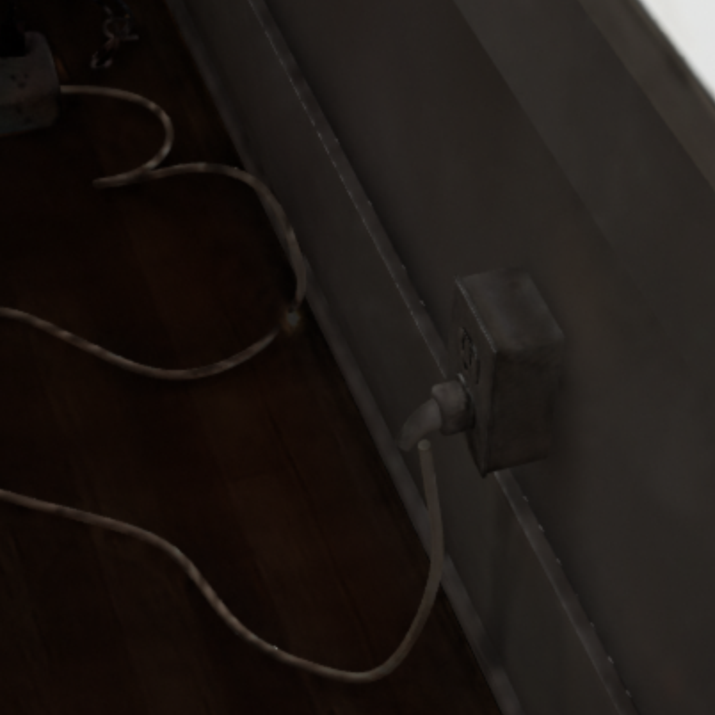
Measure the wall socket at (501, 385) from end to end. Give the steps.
Real size ≈ 12.2 cm
Edges: (495, 470), (511, 267)
Size in the image = √((511 − 495)² + (470 − 267)²) = 204 px
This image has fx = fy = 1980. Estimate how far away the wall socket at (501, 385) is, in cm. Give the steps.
Depth = focal length × real size ÷ size in the image = 1980 × 12.2 ÷ 204 = 118.4 cm
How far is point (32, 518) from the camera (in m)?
1.424
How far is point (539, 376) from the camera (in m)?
1.132
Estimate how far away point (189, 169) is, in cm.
159.0
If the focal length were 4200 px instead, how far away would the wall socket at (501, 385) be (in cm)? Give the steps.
Depth = focal length × real size ÷ size in the image = 4200 × 12.2 ÷ 204 = 251.2 cm
